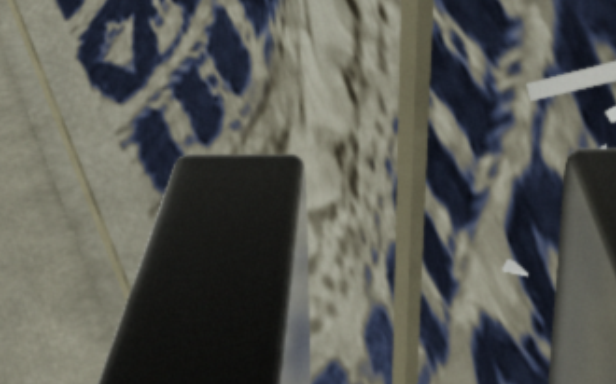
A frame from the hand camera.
<question>Estimate how far from the lens pixel <144, 166> is. Answer in a sentence.</question>
<answer>The distance from the camera to pixel <144, 166> is 319 millimetres.</answer>
<question>camera to pixel <583, 345> distance pls
Answer in a sentence.</question>
<answer>The estimated depth of pixel <583, 345> from the camera is 61 millimetres.</answer>
<question>Please estimate how far pixel <243, 329> lies from pixel <238, 159>. Answer in a sentence.</question>
<answer>Pixel <243, 329> and pixel <238, 159> are 17 millimetres apart.</answer>
<question>closer one? pixel <219, 27> / pixel <196, 200>
Answer in a sentence.</question>
<answer>The nearer to the camera, of pixel <219, 27> and pixel <196, 200>, is pixel <196, 200>.</answer>
<question>Depth-wise, pixel <98, 371> or pixel <238, 159>: which comes first? Answer in a sentence.</question>
<answer>Between pixel <98, 371> and pixel <238, 159>, the one more in the foreground is pixel <238, 159>.</answer>
